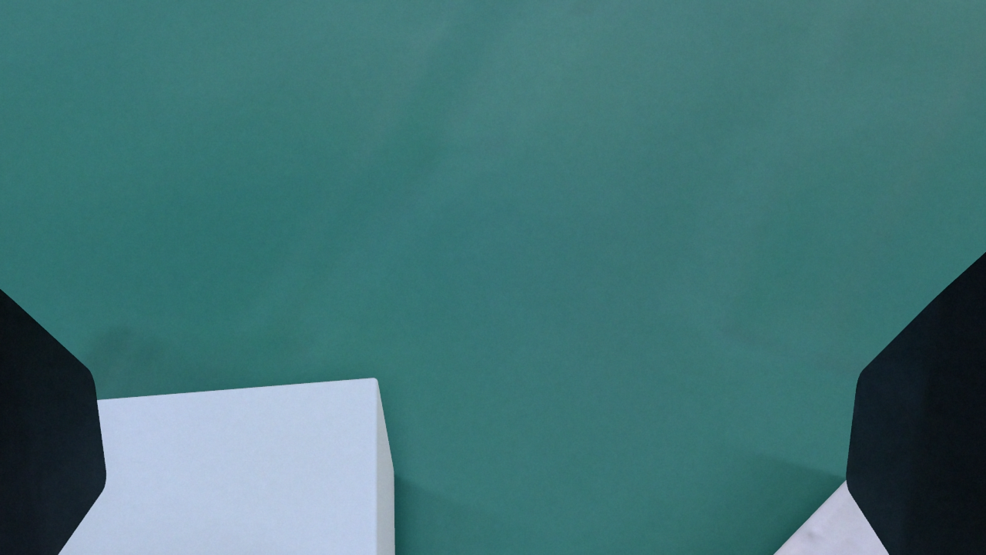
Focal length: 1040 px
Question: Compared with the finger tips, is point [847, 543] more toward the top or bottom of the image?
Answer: Bottom

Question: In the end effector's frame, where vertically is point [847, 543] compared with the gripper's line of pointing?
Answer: Down 4.6 centimeters

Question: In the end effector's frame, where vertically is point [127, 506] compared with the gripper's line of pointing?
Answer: Down 4.5 centimeters

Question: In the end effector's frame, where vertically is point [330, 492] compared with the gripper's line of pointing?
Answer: Down 4.3 centimeters

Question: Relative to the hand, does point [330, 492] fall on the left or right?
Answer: Left

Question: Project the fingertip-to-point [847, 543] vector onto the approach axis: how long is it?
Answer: Approximately 5.2 centimeters

